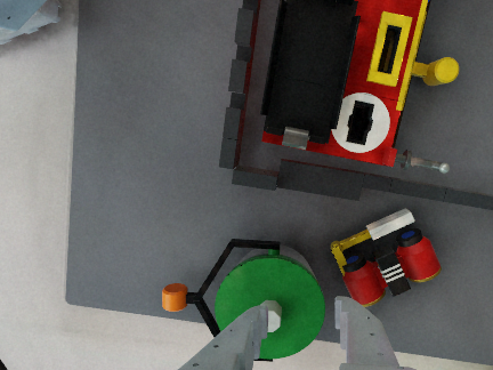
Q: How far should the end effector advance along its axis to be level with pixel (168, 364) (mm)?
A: 85 millimetres ahead.
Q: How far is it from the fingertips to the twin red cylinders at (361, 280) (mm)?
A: My estimate: 68 millimetres.
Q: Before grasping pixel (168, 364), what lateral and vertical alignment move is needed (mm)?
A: Just 91 millimetres left and 83 millimetres down.
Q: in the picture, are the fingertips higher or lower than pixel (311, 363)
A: In the picture, the fingertips appear higher than pixel (311, 363).
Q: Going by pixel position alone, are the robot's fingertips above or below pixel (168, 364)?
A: The robot's fingertips appear above pixel (168, 364) in the picture.
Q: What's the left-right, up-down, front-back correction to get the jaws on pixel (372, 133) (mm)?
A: Travel 29 millimetres right, 69 millimetres up and 38 millimetres forward.
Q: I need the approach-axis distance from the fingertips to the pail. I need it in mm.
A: 48 millimetres along the approach axis.
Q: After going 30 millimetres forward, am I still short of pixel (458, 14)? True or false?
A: true
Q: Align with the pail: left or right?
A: Left, as far as I can tell.
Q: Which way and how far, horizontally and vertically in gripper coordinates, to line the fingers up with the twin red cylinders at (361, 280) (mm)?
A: In the tool frame, pointing the fingers straight at the twin red cylinders at (361, 280) calls for a shift of 30 millimetres right and 13 millimetres down.
